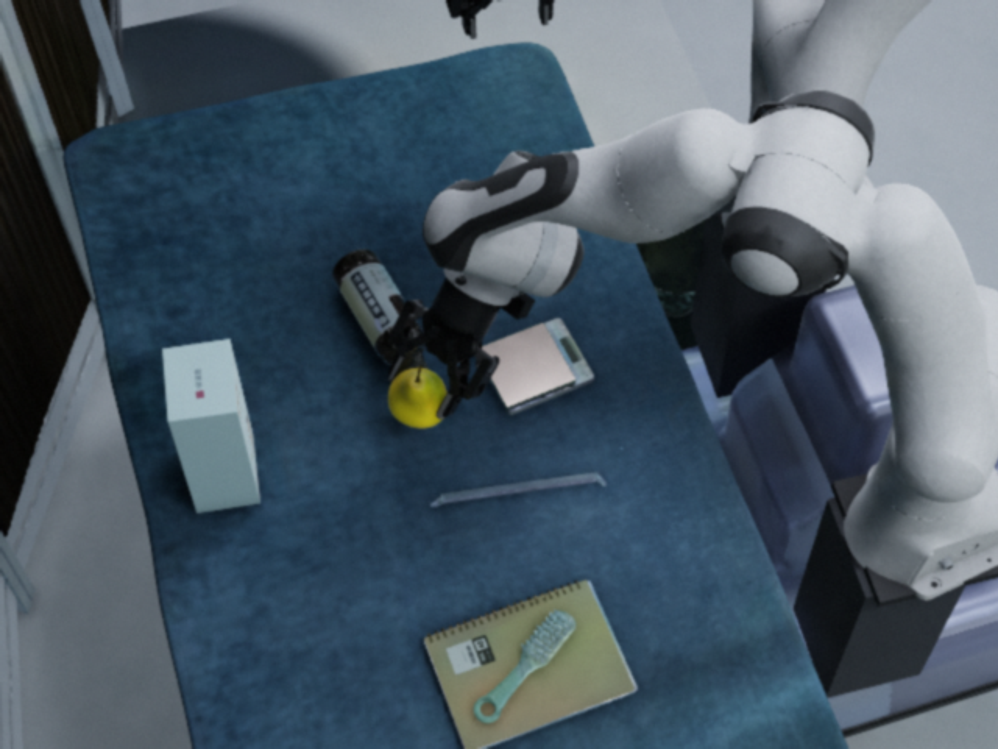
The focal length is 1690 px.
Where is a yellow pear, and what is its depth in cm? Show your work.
Position in the image: (409, 406)
Opposite edges: (410, 426), (423, 368)
Size in pixels = sqrt((423 - 410)^2 + (426 - 368)^2) = 59 px
Actual size ≈ 7.4 cm
Distance = focal length * actual size / size in pixels = 1690 * 7.4 / 59 = 212.0 cm
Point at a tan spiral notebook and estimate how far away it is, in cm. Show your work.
Position in the image: (599, 671)
Opposite edges: (444, 696), (612, 633)
Size in pixels = sqrt((612 - 444)^2 + (696 - 633)^2) = 179 px
Actual size ≈ 21.1 cm
Distance = focal length * actual size / size in pixels = 1690 * 21.1 / 179 = 199.2 cm
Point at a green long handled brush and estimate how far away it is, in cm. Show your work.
Position in the image: (554, 638)
Opposite edges: (479, 720), (568, 613)
Size in pixels = sqrt((568 - 479)^2 + (720 - 613)^2) = 139 px
Actual size ≈ 16.7 cm
Distance = focal length * actual size / size in pixels = 1690 * 16.7 / 139 = 203.0 cm
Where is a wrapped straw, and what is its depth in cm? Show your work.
Position in the image: (474, 493)
Opposite edges: (438, 498), (603, 478)
Size in pixels = sqrt((603 - 438)^2 + (498 - 478)^2) = 166 px
Actual size ≈ 20.7 cm
Distance = focal length * actual size / size in pixels = 1690 * 20.7 / 166 = 210.7 cm
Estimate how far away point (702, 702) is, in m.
1.967
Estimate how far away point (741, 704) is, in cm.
196.7
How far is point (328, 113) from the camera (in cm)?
242.2
